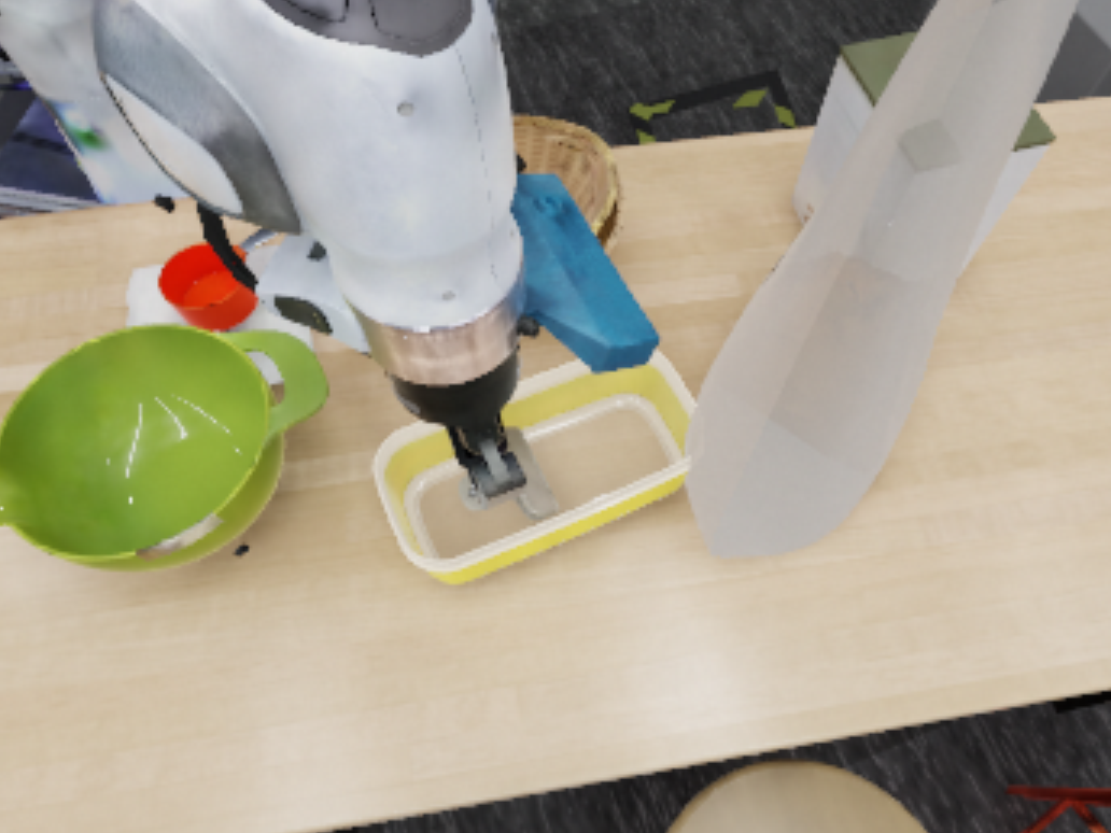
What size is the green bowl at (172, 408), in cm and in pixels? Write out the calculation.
Actual size ≈ 19.4 cm
Edge pixels: (27, 384), (273, 492)
Size in the image = √((273 - 27)² + (492 - 384)²) = 269 px
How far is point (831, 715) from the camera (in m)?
0.521
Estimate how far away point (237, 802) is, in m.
0.491
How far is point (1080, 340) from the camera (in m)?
0.657
